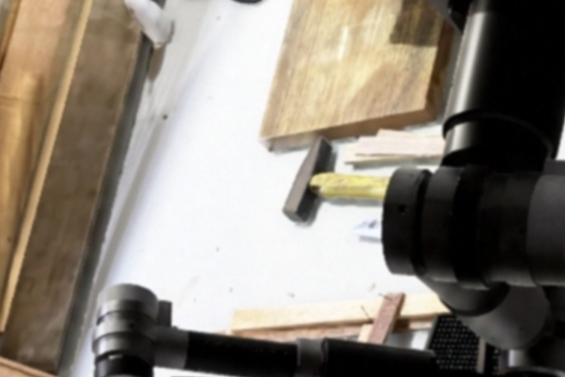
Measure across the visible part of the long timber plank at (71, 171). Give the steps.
Actual size ≈ 6.2 cm
Endpoints: (48, 165), (105, 180)
Apparent size = √((105 - 48)² + (180 - 165)²) = 59 px
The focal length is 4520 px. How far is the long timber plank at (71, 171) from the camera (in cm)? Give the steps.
Depth = focal length × actual size / apparent size = 4520 × 6.2 / 59 = 475.0 cm
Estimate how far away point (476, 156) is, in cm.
349.9
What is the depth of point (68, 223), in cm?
449.6
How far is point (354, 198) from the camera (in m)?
4.348
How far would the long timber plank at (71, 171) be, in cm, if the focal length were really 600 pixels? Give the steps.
Depth = focal length × actual size / apparent size = 600 × 6.2 / 59 = 63.1 cm
